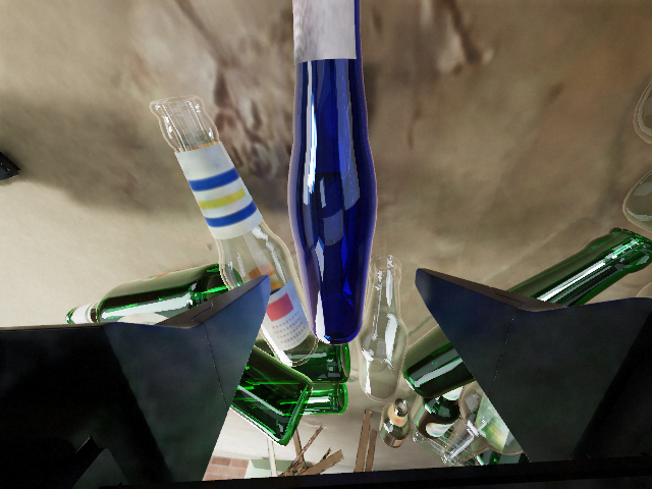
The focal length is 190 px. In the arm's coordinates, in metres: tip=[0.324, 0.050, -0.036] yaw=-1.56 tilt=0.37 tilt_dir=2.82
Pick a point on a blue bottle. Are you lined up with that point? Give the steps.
Blue bottle: at (326, 161)
Spot straight below the gripper: (343, 256)
Error right in the image: about -0.009 m
Error up in the image: about 0.057 m
Image right, in the arm's axes = (cos(yaw), sin(yaw)) = (cos(-1.56), sin(-1.56)) = (0.011, -1.000)
Image up, in the arm's axes = (-sin(yaw), cos(yaw)) = (1.000, 0.011)
Move = error right * image right + error up * image up = -0.009 * (0.011, -1.000) + 0.057 * (1.000, 0.011) = (0.057, 0.010) m
Target = tip + move = (0.324, 0.050) + (0.057, 0.010) = (0.381, 0.060) m
Distance to move = sqrt(0.057^2 + 0.010^2) = 0.058 m
Lined up (within 0.02 m)? 0.058 >= 0.02, so no
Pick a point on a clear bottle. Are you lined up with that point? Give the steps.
Clear bottle: at (192, 126)
Spot straight below the gripper: (343, 256)
Error right in the image: about -0.083 m
Error up in the image: about 0.072 m
Image right, in the arm's axes = (cos(yaw), sin(yaw)) = (cos(-1.56), sin(-1.56)) = (0.011, -1.000)
Image up, in the arm's axes = (-sin(yaw), cos(yaw)) = (1.000, 0.011)
Move = error right * image right + error up * image up = -0.083 * (0.011, -1.000) + 0.072 * (1.000, 0.011) = (0.071, 0.084) m
Target = tip + move = (0.324, 0.050) + (0.071, 0.084) = (0.395, 0.134) m
Distance to move = sqrt(0.071^2 + 0.084^2) = 0.110 m
Lined up (within 0.02 m)? 0.110 >= 0.02, so no
